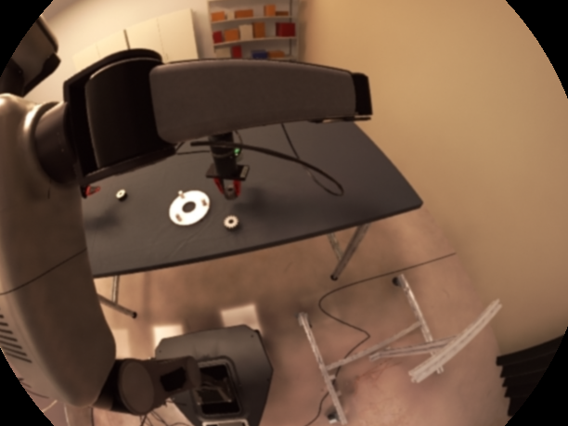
Question: Please verify whether the lens is less than 2000 mm from the surface at <220, 281>. (Y/N)
Answer: Y

Question: I'm trying to tell which is farther from the camera, the silver carrier plate near <198, 213> or the surface at <284, 162>.
Answer: surface at <284, 162>

Question: From the camera's point of view, which is nearer: the surface at <305, 191> or the surface at <445, 198>?
Answer: surface at <305, 191>

Question: Work out how far the surface at <220, 281> is from the silver carrier plate near <198, 213>. In mm, please. Leave out the unit.
Answer: 951

